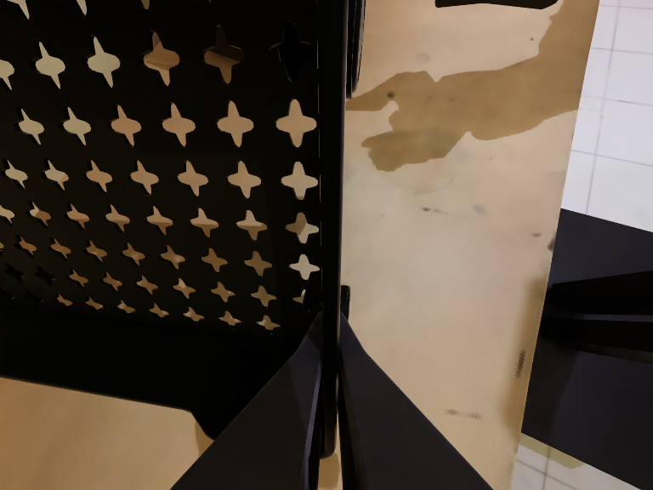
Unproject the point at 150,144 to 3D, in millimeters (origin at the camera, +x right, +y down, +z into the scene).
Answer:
(-78, -45, 101)

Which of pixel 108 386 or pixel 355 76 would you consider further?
pixel 108 386

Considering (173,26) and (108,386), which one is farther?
(108,386)

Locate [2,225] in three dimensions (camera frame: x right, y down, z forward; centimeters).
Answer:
(-19.5, -1.2, 13.7)

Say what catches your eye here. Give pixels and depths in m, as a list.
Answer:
- black plastic crate [171, 348]: 0.141 m

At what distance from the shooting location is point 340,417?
80 millimetres

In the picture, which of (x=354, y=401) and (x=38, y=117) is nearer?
(x=354, y=401)

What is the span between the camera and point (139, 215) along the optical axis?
0.119m

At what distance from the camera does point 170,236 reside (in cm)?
12.2

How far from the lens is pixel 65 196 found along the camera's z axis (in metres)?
0.120

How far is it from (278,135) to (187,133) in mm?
40

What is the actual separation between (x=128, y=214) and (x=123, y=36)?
7.7 centimetres

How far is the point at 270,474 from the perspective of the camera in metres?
0.036

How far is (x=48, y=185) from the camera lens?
0.119 metres

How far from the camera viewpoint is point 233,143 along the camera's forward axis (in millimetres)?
96

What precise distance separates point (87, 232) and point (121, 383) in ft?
0.282

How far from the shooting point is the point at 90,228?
0.128 m

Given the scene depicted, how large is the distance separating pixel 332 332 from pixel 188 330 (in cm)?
13.5
